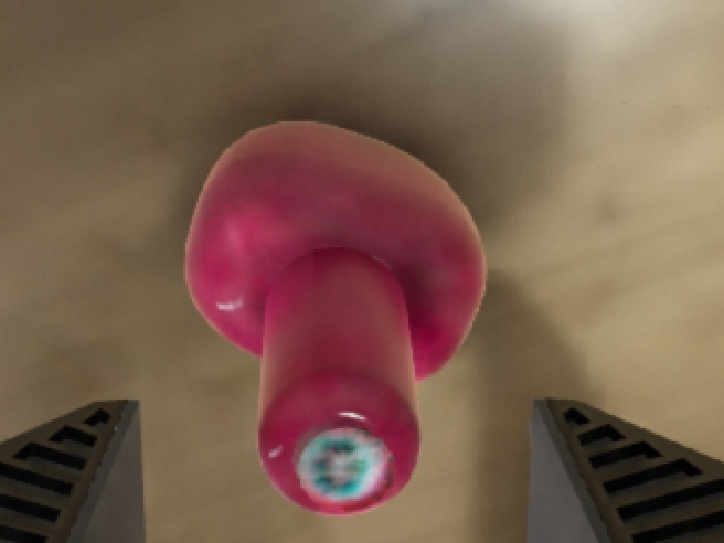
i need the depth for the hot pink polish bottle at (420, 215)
Maybe 17.0 cm.
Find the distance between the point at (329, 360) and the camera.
13.5 cm.
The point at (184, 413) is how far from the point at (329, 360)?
Roughly 8.6 cm in a straight line.
